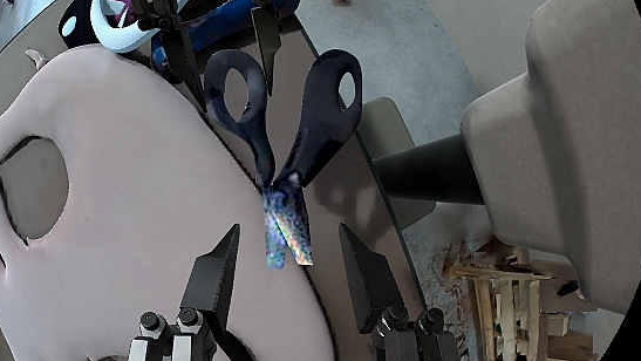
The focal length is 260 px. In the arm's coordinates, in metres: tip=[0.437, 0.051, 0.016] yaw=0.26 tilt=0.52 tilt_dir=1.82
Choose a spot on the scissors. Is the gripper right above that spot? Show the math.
Scissors: pixel (311, 155)
Going straight down, the gripper lands at: (288, 219)
Error right in the image: about 0.014 m
Error up in the image: about 0.041 m
Image right, in the arm's axes = (cos(yaw), sin(yaw)) = (cos(0.26), sin(0.26)) = (0.966, 0.257)
Image up, in the arm's axes = (-sin(yaw), cos(yaw)) = (-0.257, 0.966)
Move = error right * image right + error up * image up = 0.014 * (0.966, 0.257) + 0.041 * (-0.257, 0.966) = (0.003, 0.043) m
Target = tip + move = (0.437, 0.051) + (0.003, 0.043) = (0.440, 0.094) m
Distance to move = sqrt(0.003^2 + 0.043^2) = 0.043 m
Lined up (within 0.02 m)? 0.043 >= 0.02, so no
